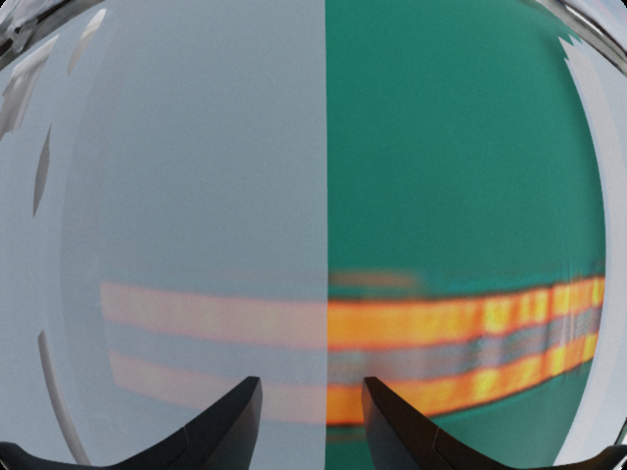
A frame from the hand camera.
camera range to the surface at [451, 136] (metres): 0.097
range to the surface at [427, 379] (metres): 0.091
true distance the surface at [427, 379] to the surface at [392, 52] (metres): 0.144
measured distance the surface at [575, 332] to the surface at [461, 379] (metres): 0.085
